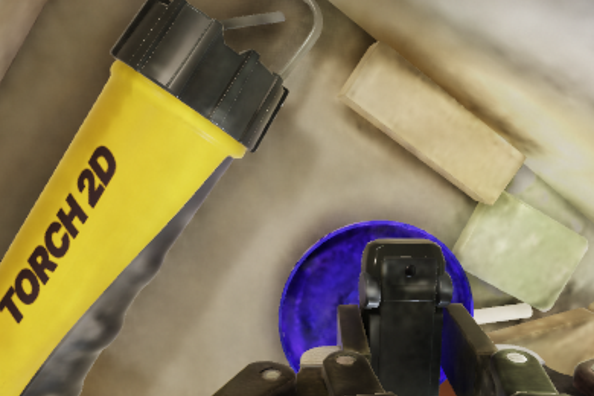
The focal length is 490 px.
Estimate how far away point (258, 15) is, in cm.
17.7
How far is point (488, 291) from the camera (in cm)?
23.3
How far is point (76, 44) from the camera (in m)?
0.176
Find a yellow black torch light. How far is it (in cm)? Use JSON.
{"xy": [25, 338], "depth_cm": 14.8}
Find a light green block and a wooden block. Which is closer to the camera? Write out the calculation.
Light green block: at (504, 235), depth: about 21.5 cm
Wooden block: at (381, 92), depth: about 18.5 cm
Compare the depths: 18.5 < 21.5
Answer: wooden block
